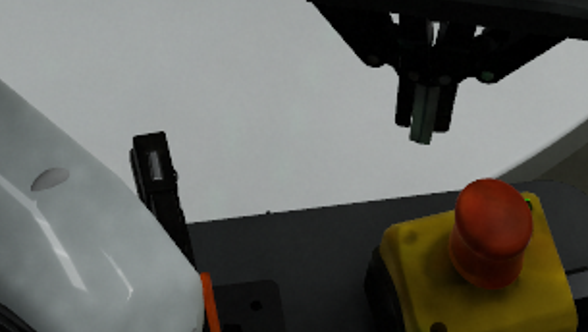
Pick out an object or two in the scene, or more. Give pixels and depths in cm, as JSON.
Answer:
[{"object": "emergency stop button", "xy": [490, 278], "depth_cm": 180.9}]

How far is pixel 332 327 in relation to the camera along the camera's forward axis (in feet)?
6.160

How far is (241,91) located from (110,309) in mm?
721

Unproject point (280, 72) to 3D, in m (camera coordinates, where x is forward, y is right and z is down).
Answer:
(2.117, -0.007, -0.049)

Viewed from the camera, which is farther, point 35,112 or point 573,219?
point 573,219

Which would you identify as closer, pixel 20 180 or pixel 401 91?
pixel 20 180

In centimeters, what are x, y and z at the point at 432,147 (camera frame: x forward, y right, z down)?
(209.3, 7.1, -0.9)

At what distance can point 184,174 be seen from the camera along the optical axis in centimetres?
208.5

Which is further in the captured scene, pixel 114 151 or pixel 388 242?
pixel 114 151

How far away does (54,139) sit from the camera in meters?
1.438

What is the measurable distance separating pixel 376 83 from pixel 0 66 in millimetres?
195

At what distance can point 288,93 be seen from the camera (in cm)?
211.0

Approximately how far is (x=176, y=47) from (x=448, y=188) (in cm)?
16.4

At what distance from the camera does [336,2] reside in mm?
1595

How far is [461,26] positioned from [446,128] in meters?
0.071

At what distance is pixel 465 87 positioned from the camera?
6.929 feet

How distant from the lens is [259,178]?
208.4 centimetres

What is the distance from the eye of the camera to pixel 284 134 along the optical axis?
2097mm
